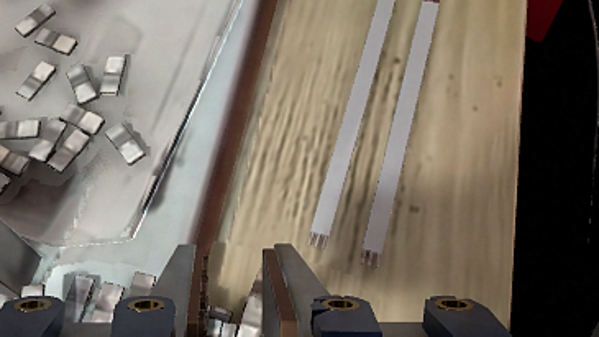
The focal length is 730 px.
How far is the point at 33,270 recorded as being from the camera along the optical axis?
222 millimetres

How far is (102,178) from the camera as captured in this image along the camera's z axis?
0.775ft

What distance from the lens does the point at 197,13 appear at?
26.3 centimetres

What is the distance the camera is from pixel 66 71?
0.824ft

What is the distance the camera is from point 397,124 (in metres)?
0.260

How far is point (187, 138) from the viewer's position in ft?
0.804

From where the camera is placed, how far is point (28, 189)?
9.26 inches

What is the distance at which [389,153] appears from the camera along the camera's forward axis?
0.837 ft

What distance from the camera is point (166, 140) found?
241 millimetres

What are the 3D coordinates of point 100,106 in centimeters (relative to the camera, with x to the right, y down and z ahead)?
(-6.9, -2.2, 24.8)

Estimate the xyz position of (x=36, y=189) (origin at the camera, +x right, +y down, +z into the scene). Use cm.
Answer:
(-8.7, 0.7, 23.5)
